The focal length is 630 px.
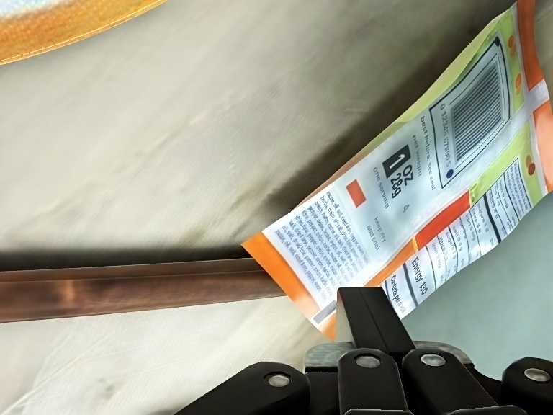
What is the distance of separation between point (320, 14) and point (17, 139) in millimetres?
93

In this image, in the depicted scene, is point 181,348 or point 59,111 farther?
point 181,348

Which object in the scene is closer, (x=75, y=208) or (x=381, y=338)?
(x=381, y=338)

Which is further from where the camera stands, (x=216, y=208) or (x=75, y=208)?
(x=216, y=208)

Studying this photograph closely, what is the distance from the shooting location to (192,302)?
0.718 ft

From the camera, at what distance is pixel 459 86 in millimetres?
204

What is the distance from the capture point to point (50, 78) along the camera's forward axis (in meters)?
0.153

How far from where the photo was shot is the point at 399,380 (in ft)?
0.383

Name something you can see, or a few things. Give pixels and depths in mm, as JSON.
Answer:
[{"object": "wooden spoon", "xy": [92, 296], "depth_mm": 189}, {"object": "snack packet", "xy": [407, 205], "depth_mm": 237}]

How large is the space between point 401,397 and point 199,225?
0.120 metres

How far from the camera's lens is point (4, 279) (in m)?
0.170

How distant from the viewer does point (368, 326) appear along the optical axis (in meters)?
0.144

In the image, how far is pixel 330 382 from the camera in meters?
0.126

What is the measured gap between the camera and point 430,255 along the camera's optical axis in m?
0.267

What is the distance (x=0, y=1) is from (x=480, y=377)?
0.120 m

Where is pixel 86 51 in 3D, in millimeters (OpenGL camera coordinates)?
(-47, 38, -153)

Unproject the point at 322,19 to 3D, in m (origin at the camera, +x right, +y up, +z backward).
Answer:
(0.014, 0.056, -0.188)

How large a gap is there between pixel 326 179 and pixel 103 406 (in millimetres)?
129
